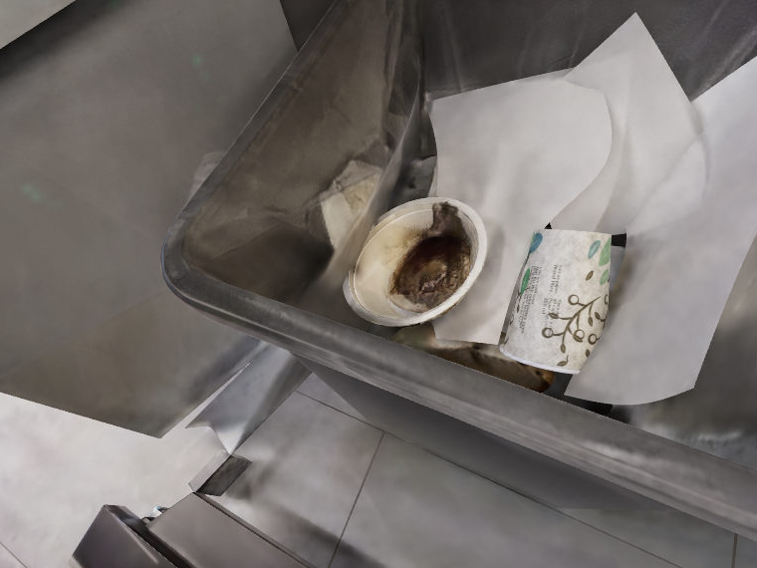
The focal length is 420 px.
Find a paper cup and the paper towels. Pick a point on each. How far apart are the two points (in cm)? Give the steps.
Paper cup: pixel (575, 310), depth ≈ 33.8 cm
Paper towels: pixel (589, 117), depth ≈ 36.5 cm
Offset across the image ≈ 16.8 cm
Depth offset = 36.5 − 33.8 = 2.7 cm
Total distance = √(offset across the image² + depth offset²) = √(16.8² + 2.7²) = 17.0 cm
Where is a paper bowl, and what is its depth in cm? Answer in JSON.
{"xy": [435, 237], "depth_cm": 45.9}
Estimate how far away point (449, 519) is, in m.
0.62
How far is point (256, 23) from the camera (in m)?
0.39
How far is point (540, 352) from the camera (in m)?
0.35
